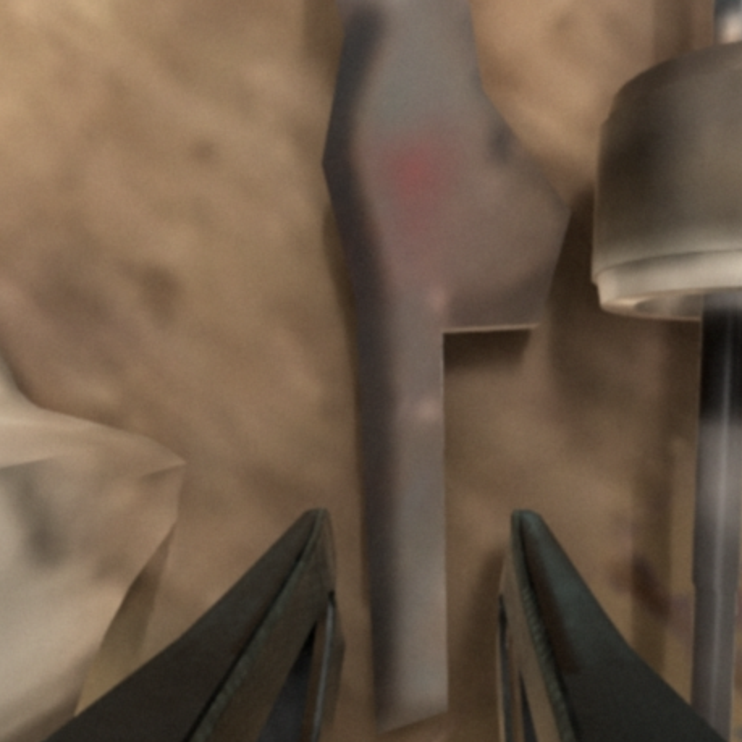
how far point (522, 283) from gripper fingers
Roughly is fine. Reply in plain English.
Measured at the fingertips, my distance to point (522, 283) is 0.04 m.
How far is point (383, 99) in front of your fingers, counting only the direction they point? Roughly is fine. Reply in plain English.
Along the gripper's pointing direction, point (383, 99) lies ahead of the fingertips by 0.04 m.
